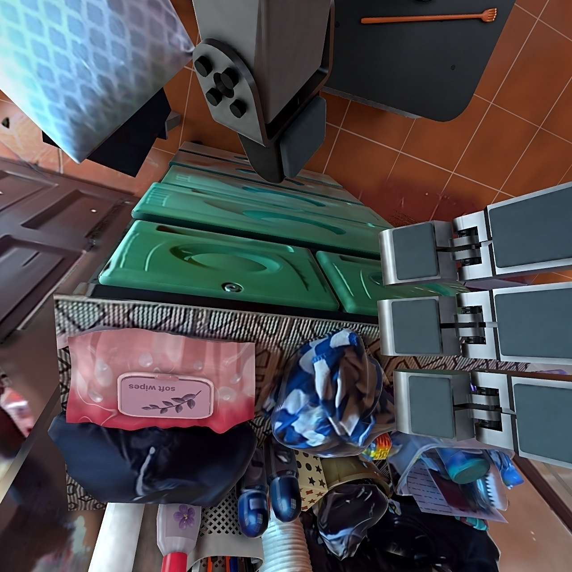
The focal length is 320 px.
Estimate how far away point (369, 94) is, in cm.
91.9
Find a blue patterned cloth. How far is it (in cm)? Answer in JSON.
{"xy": [321, 409], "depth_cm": 35.9}
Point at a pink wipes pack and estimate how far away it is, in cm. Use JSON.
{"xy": [218, 375], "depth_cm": 33.2}
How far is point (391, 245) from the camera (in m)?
0.140
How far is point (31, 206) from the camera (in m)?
0.958
